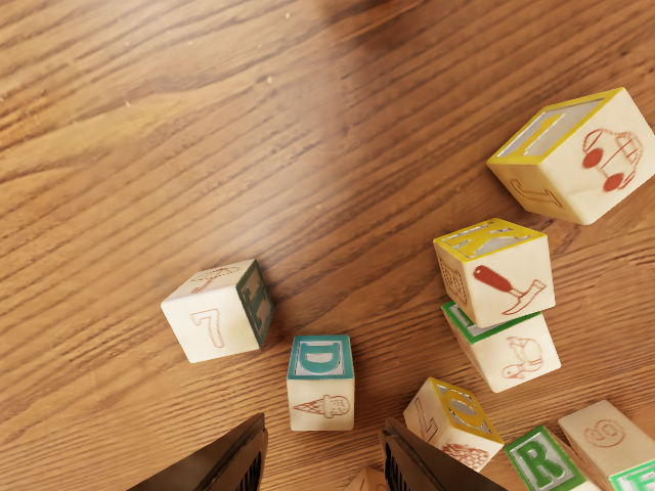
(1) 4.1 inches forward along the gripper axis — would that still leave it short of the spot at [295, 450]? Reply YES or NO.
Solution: NO
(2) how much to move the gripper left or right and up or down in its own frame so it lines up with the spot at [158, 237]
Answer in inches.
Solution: left by 3.1; up by 3.5
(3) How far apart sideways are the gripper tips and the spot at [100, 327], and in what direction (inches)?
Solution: left by 4.7
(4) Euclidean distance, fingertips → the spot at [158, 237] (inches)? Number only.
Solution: 4.6
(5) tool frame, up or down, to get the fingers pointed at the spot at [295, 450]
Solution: down
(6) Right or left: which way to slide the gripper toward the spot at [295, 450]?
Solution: left
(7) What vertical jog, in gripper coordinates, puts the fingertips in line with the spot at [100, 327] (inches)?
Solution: up by 1.6
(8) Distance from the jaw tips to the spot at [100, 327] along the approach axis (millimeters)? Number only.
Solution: 20
